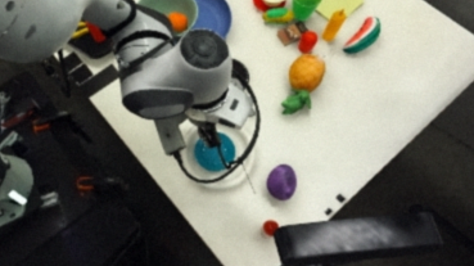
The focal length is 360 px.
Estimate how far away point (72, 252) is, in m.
0.835
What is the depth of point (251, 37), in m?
1.011
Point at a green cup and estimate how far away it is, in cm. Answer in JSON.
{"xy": [303, 9], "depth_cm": 96.4}
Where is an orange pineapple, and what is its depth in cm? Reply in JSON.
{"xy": [302, 72], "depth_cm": 88.0}
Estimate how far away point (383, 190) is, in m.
1.573
